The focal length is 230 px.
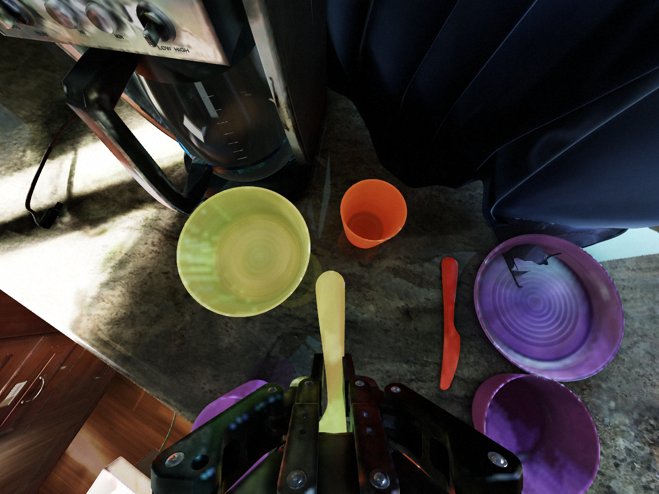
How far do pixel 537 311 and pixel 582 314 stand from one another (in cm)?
5.9

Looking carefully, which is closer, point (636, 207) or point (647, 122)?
point (647, 122)

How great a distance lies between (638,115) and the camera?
0.203 meters

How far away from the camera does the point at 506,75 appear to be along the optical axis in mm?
278

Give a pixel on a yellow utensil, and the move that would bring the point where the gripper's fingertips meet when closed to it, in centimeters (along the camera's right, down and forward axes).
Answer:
[334, 316], offset (0.1, -3.7, -0.1)

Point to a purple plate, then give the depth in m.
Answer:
(569, 294), 0.322 m

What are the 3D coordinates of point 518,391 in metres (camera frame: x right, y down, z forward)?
(0.241, 0.185, 0.297)

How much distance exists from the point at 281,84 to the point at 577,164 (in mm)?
309

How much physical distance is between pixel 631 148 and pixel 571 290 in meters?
0.194

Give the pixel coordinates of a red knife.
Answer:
(450, 339)

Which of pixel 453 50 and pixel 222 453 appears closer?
pixel 222 453

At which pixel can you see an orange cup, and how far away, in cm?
(371,200), 31.6 cm

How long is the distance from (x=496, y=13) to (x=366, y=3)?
0.148m

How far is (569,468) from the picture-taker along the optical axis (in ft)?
0.834

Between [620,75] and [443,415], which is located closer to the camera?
[443,415]

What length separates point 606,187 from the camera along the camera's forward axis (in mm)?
250

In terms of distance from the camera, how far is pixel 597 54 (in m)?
0.210

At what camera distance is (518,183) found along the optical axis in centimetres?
30.3

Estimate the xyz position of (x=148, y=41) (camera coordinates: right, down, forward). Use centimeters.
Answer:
(-9.6, -10.9, 12.3)

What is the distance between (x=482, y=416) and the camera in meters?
0.257

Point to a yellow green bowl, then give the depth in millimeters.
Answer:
[263, 238], 258 millimeters

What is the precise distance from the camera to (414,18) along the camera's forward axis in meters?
0.275
